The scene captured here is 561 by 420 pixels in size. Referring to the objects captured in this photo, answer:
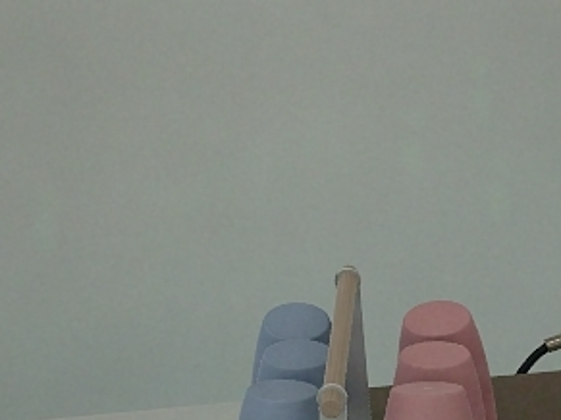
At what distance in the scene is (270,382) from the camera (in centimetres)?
146.7

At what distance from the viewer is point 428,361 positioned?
4.868ft

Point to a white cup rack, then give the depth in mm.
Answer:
(342,405), 1393 mm

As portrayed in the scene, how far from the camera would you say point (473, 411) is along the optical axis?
148.5 centimetres

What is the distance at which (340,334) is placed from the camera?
147.8 centimetres

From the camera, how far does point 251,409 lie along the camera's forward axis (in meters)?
1.433

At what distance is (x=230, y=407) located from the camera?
1803 millimetres

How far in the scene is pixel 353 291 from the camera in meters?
1.563
